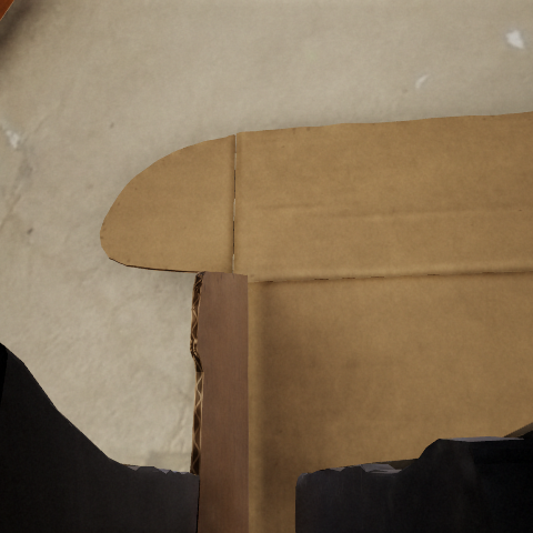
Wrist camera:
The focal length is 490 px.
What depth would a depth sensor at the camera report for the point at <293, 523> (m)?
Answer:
0.110 m.
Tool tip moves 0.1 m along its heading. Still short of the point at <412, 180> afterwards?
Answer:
No.
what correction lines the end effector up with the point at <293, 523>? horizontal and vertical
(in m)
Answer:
Right by 0.009 m / down by 0.033 m.
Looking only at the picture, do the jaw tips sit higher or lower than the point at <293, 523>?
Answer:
Higher.
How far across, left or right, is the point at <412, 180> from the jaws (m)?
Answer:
Right by 0.046 m.
